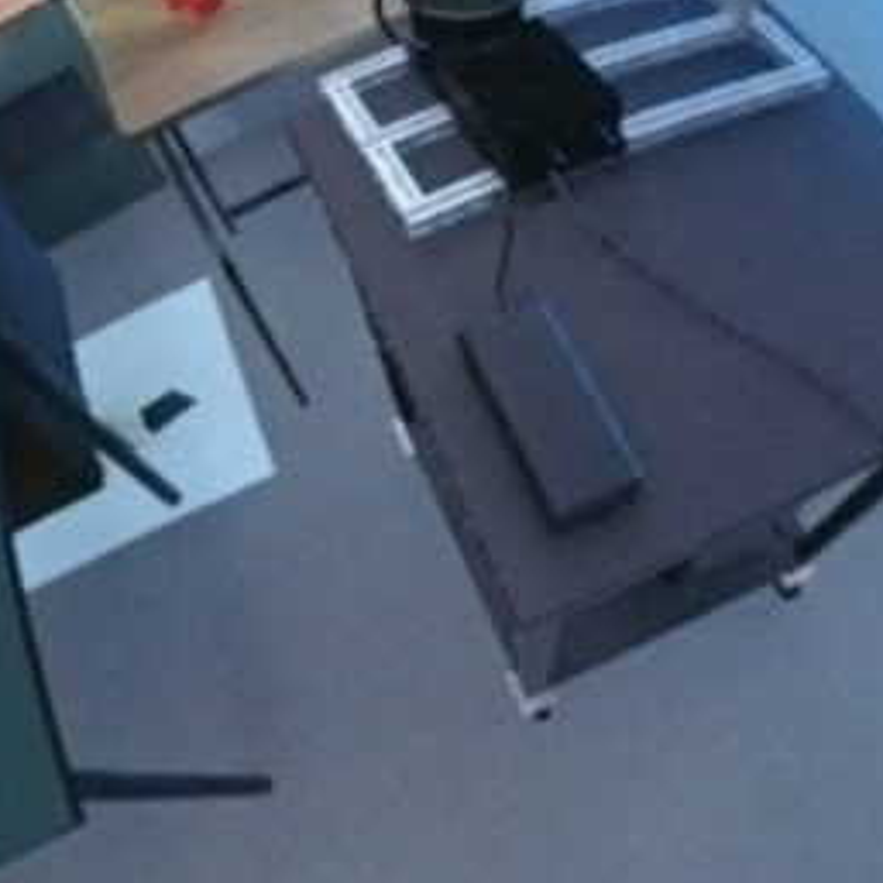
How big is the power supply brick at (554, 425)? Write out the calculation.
Actual size: about 14.1 cm
Edges: (499, 313), (601, 518)
Apparent size = sqrt((601 - 499)^2 + (518 - 313)^2) = 229 px
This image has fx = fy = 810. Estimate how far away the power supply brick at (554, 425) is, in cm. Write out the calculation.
Distance from the camera = focal length * actual size / apparent size = 810 * 14.1 / 229 = 49.9 cm
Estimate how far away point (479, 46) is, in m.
0.51
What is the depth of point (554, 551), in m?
0.47
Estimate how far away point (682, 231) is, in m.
0.54
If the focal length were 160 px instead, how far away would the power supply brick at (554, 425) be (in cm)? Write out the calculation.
Distance from the camera = focal length * actual size / apparent size = 160 * 14.1 / 229 = 9.9 cm
